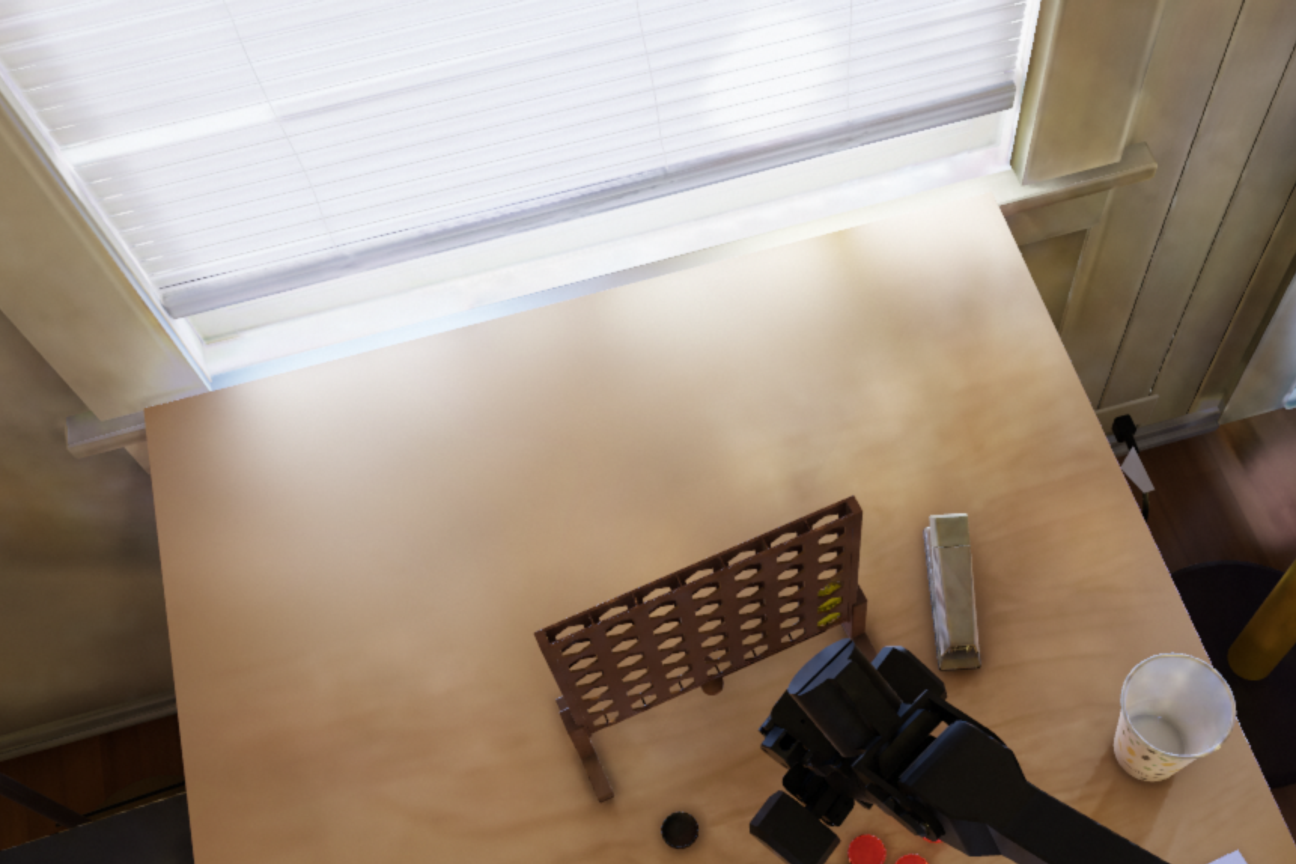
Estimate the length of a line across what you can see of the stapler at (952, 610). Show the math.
True size ≈ 13.8 cm
Endpoints: (944, 515), (958, 669)
Size in pixels = √((958 - 944)² + (669 - 515)²) = 155 px
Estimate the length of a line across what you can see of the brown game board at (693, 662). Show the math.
True size ≈ 27.3 cm
Endpoints: (561, 720), (862, 590)
Size in pixels = √((862 - 561)² + (720 - 590)²) = 328 px
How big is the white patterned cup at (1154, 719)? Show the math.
True size ≈ 11.1 cm
Endpoints: (1114, 742), (1225, 680)
Size in pixels = √((1225 - 1114)² + (742 - 680)²) = 127 px
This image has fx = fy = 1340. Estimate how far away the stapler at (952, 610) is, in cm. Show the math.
Distance from the camera = focal length × true size / size in pixels = 1340 × 13.8 / 155 = 119.3 cm
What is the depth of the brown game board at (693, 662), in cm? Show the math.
Distance from the camera = focal length × true size / size in pixels = 1340 × 27.3 / 328 = 111.5 cm
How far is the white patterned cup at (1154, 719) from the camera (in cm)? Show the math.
Distance from the camera = focal length × true size / size in pixels = 1340 × 11.1 / 127 = 117.1 cm
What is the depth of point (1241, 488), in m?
2.106
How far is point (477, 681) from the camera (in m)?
1.218
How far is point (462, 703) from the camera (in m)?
1.209
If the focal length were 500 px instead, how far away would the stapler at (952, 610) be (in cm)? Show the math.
Distance from the camera = focal length × true size / size in pixels = 500 × 13.8 / 155 = 44.5 cm
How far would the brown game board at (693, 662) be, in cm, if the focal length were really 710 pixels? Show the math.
Distance from the camera = focal length × true size / size in pixels = 710 × 27.3 / 328 = 59.1 cm
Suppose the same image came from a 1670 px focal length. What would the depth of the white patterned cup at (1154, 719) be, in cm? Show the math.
Distance from the camera = focal length × true size / size in pixels = 1670 × 11.1 / 127 = 146.0 cm
